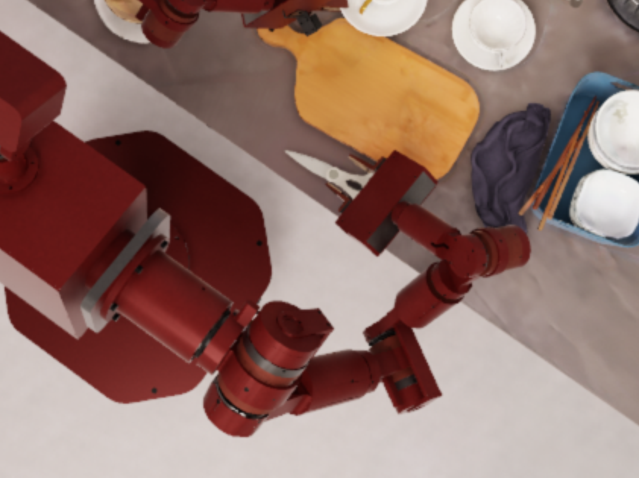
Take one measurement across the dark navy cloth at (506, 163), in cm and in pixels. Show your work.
Physical span ~ 10.7 cm
Edges: (470, 156), (537, 170)
Apparent span = sqrt((537 - 470)**2 + (170 - 156)**2) = 68 px
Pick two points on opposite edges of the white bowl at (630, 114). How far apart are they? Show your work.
Physical span ~ 11.5 cm
Edges: (633, 89), (633, 166)
Apparent span = 166 - 89 = 77 px
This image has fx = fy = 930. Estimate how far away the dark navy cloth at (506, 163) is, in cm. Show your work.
Distance = focal length * physical span / apparent span = 930 * 10.7 / 68 = 146.3 cm
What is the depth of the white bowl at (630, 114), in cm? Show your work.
Distance = focal length * physical span / apparent span = 930 * 11.5 / 77 = 138.9 cm
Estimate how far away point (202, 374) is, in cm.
213.0
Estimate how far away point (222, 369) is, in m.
1.15
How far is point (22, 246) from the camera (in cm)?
108.1
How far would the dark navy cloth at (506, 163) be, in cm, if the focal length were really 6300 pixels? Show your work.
Distance = focal length * physical span / apparent span = 6300 * 10.7 / 68 = 991.3 cm
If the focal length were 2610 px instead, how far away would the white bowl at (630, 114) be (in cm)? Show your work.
Distance = focal length * physical span / apparent span = 2610 * 11.5 / 77 = 389.8 cm
